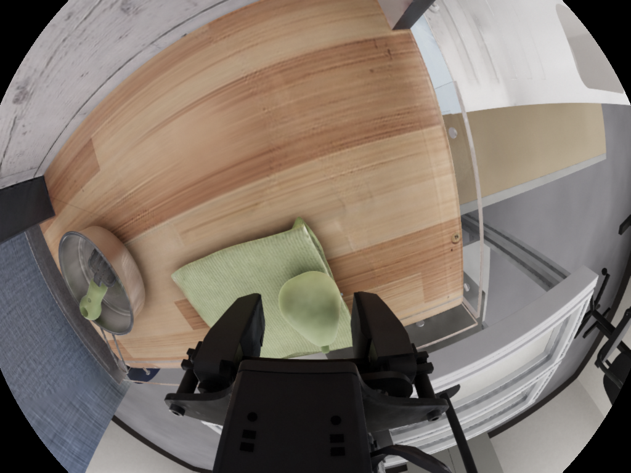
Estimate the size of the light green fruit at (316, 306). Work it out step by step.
Real size ≈ 3.6 cm
Edge pixels: (286, 281), (338, 325)
Apparent size = sqrt((338 - 286)^2 + (325 - 281)^2) = 68 px
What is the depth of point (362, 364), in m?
0.079
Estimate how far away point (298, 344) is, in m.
0.166
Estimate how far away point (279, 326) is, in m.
0.159
